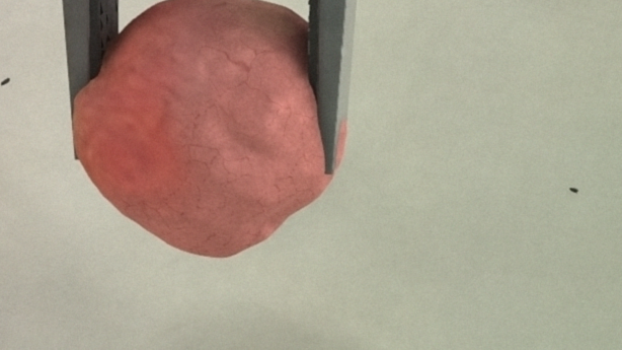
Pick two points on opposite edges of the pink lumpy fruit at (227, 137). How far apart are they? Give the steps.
True size: about 6.0 cm
Edges: (133, 19), (290, 215)
Size in the image = sqrt((290 - 133)^2 + (215 - 19)^2) = 251 px
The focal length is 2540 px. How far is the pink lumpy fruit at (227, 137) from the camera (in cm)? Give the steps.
Depth = focal length * true size / size in the image = 2540 * 6.0 / 251 = 60.7 cm
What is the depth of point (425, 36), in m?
0.744
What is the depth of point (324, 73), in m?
0.596
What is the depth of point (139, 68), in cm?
59.2
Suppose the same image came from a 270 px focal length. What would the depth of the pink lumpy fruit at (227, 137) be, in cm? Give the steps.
Depth = focal length * true size / size in the image = 270 * 6.0 / 251 = 6.5 cm
